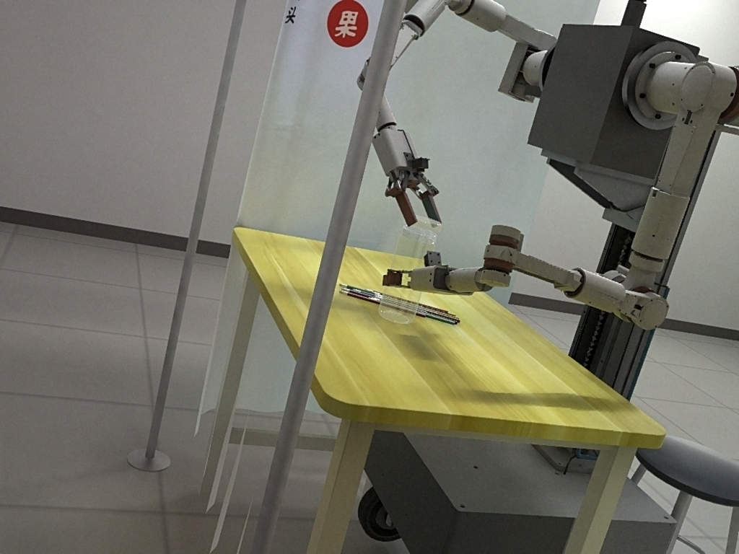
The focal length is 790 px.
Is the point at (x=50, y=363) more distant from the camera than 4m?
no

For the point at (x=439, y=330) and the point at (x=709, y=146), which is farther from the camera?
I'd go with the point at (x=709, y=146).

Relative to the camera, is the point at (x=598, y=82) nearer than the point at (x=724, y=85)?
no

